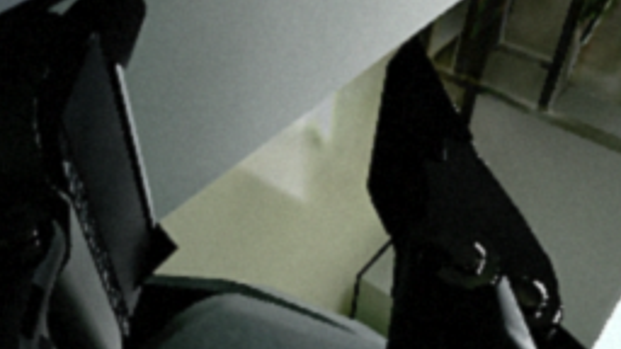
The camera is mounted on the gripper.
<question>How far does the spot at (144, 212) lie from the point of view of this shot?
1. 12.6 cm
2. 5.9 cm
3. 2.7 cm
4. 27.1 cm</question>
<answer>1. 12.6 cm</answer>
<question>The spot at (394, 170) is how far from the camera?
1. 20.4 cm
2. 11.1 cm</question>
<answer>2. 11.1 cm</answer>
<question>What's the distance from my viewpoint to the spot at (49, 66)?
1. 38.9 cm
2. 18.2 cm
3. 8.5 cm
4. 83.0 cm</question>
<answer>3. 8.5 cm</answer>
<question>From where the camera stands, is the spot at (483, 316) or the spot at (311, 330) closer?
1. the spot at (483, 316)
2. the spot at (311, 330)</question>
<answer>1. the spot at (483, 316)</answer>
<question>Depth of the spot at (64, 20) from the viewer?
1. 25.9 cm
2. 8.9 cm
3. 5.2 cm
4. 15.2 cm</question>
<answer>2. 8.9 cm</answer>
